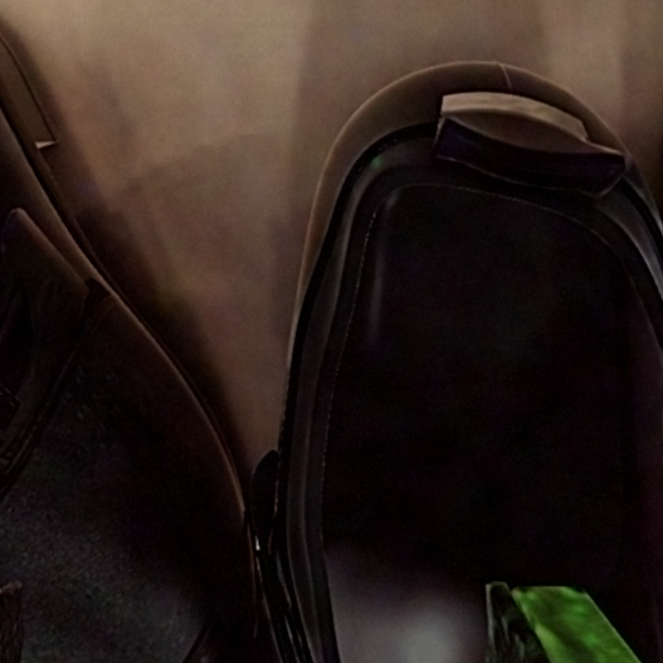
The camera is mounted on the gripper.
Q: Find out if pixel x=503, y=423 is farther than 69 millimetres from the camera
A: Yes.
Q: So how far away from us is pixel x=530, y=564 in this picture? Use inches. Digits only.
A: 6.4
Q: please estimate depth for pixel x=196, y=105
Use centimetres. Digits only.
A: 17.0
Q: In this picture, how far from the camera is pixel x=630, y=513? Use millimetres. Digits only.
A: 136
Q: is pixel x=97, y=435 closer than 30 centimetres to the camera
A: Yes.
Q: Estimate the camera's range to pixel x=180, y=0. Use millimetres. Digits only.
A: 161
